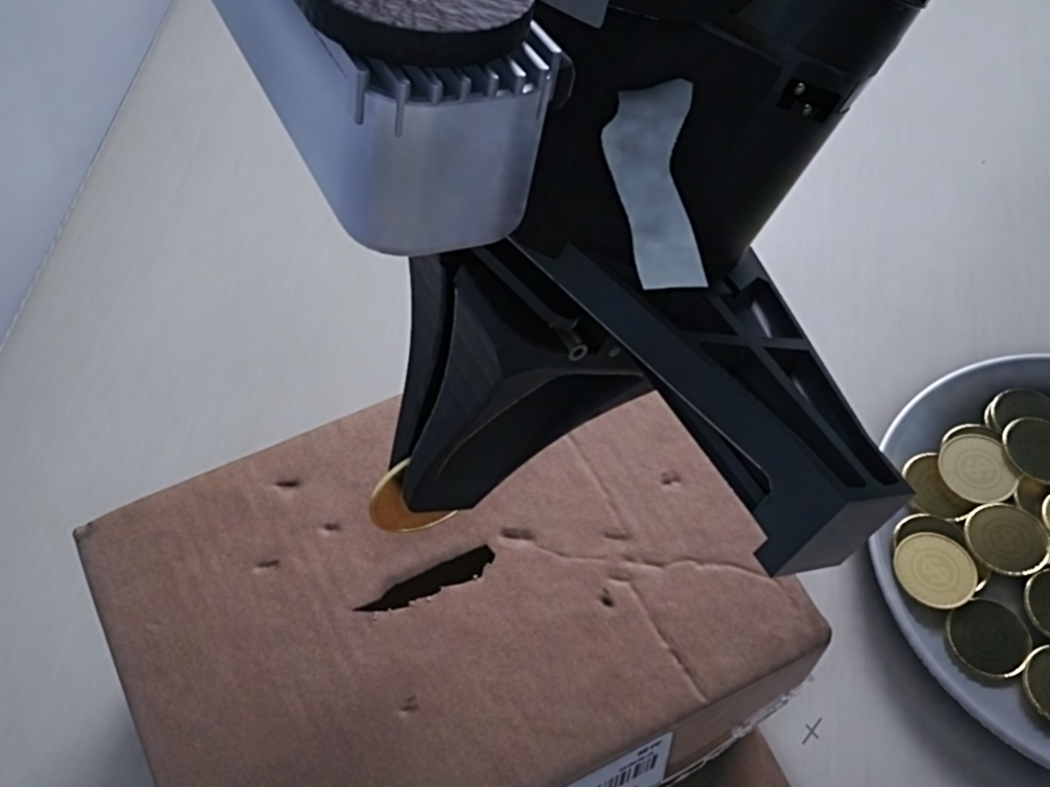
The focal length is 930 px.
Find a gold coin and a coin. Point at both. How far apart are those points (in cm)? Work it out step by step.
Gold coin: pixel (935, 585), depth ≈ 38.5 cm
Coin: pixel (982, 470), depth ≈ 40.9 cm
Offset across the image ≈ 5.8 cm
Depth offset = 40.9 - 38.5 = 2.4 cm
Distance = √(offset across the image² + depth offset²) = √(5.8² + 2.4²) = 6.3 cm
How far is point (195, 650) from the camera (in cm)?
26.8
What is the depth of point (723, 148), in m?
0.149
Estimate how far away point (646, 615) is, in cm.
27.6
